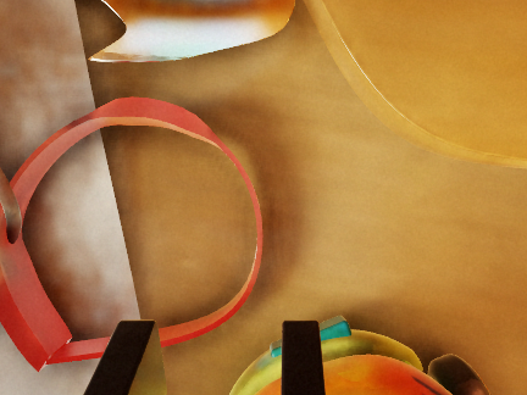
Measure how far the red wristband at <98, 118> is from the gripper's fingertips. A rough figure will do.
About 0.09 m straight-line.
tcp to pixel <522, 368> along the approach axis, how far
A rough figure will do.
Pixel <522, 368> is 0.05 m ahead.
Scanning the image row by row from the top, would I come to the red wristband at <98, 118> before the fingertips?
Yes.
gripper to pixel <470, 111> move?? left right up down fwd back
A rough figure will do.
Shift 0.08 m right, 0.03 m up and 0.08 m forward.
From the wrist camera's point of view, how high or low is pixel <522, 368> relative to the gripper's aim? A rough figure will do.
Roughly 0.06 m down.
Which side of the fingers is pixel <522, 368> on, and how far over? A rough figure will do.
About 0.10 m right, I think.
